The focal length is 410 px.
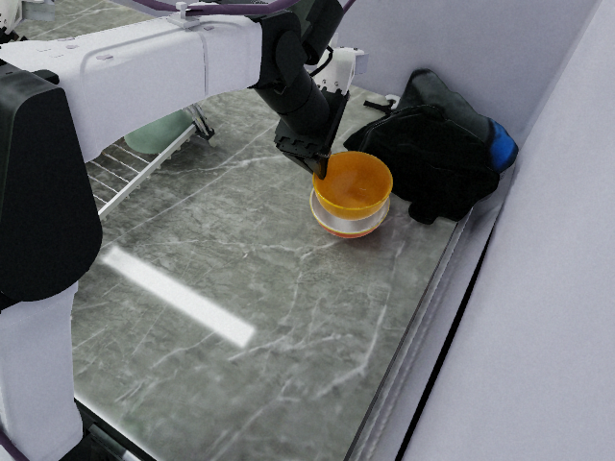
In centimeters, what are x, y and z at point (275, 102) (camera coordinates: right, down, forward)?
(-3.5, -13.8, 44.0)

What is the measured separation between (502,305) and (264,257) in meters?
0.38

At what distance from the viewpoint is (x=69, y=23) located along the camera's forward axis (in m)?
0.97

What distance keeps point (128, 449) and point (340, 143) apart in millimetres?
561

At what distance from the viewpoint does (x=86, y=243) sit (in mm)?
253

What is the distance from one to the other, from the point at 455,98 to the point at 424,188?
17.0cm

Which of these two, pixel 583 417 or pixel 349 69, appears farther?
pixel 349 69

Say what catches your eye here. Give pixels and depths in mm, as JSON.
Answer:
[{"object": "silver dish rack", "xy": [205, 133], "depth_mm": 682}, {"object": "yellow bowl", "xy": [345, 191], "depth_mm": 617}, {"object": "black cloth", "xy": [412, 143], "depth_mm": 666}]

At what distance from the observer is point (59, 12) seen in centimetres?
100.1

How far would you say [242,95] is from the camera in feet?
2.67

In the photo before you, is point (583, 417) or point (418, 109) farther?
point (418, 109)

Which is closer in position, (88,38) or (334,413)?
(88,38)

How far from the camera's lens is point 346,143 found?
2.396 feet

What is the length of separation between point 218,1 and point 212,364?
1.393 ft

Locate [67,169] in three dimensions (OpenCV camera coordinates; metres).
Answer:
(-0.128, -0.033, 0.218)

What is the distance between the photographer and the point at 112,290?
605mm

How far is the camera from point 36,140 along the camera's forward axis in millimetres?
197

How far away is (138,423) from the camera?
0.51m
